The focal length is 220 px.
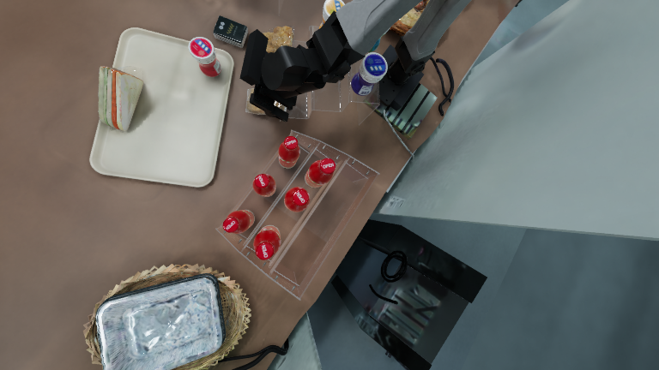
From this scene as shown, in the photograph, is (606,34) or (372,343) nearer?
(606,34)

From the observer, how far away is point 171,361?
457 millimetres

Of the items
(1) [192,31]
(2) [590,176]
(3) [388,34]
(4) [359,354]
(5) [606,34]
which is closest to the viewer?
(2) [590,176]

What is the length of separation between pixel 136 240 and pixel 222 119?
359 millimetres

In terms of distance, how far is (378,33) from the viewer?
0.356 meters

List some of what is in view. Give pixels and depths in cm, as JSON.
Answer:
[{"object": "white tray", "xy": [191, 99], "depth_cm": 58.5}, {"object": "wrapped sandwich", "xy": [119, 91], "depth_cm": 48.0}, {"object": "black pack", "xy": [237, 30], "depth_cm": 60.5}]

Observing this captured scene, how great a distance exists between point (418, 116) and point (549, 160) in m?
0.427

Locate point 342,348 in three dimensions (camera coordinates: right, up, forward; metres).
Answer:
(0.081, -0.990, 1.349)

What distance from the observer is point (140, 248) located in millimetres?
534

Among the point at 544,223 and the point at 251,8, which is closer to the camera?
the point at 544,223

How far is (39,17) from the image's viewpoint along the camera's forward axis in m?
0.528

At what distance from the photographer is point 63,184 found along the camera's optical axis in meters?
0.511

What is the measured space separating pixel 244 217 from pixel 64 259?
0.433m

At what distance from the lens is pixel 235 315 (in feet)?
1.783

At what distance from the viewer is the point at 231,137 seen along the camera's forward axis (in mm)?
601

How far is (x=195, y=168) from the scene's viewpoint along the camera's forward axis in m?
0.572

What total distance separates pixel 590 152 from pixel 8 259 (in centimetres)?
106.9

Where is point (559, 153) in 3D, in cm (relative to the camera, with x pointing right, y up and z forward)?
(33.8, 4.6, 32.6)
